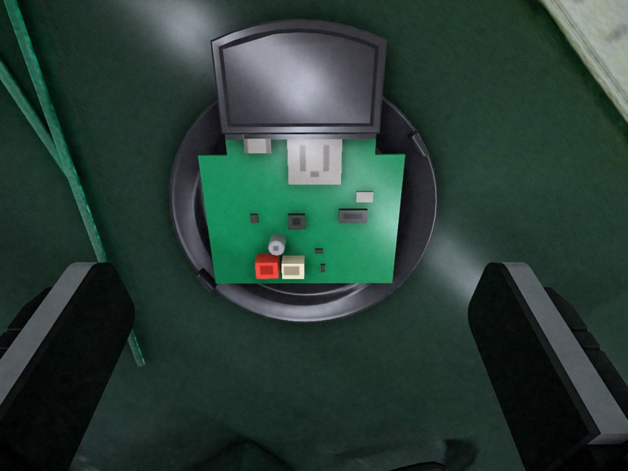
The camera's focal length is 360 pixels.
1. From the tips of the fingers, how far is it to the green strip at 62,153?
approx. 88 millimeters
2. Does the hand's line of travel pass the circuit board module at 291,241 at a distance of 30 millimeters or less? True or false?
true
3. For alignment with pixel 218,52, is a left correction of the hand required? True or false?
true
4. Please estimate the fingertips' distance from pixel 252,211.
approx. 31 millimeters
5. For alignment with pixel 67,194, would you move the gripper left or right?
left
